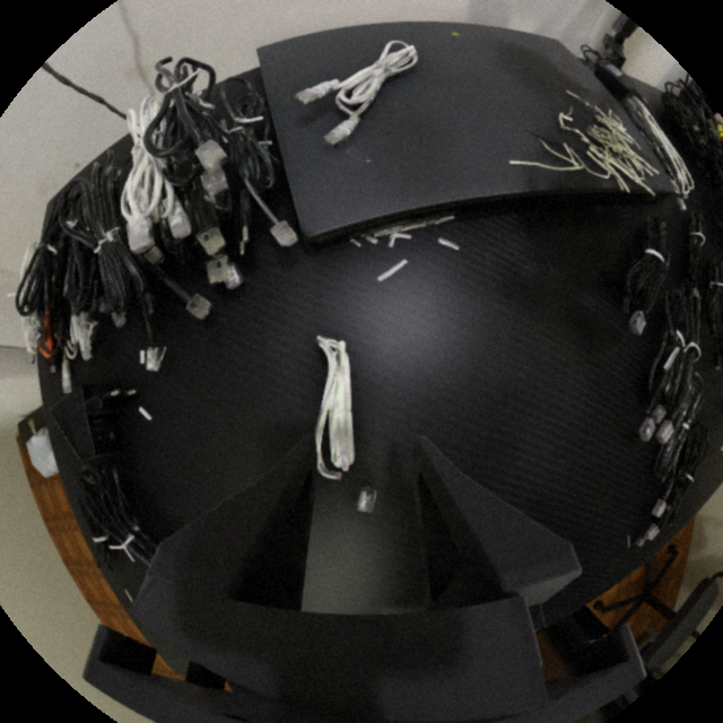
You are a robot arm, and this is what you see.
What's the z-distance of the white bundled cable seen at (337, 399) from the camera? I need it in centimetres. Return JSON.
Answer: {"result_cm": 14.5}
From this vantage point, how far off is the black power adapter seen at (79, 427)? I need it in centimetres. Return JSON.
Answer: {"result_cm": 14.0}
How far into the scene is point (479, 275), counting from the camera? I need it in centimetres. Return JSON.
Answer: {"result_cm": 16.8}
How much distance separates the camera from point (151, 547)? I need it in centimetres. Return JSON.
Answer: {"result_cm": 14.9}
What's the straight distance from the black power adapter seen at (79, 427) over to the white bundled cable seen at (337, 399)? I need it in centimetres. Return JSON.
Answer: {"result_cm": 18.6}
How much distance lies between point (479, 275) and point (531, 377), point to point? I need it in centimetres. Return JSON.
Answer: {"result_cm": 7.1}
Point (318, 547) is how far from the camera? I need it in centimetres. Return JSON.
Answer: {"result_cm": 16.3}
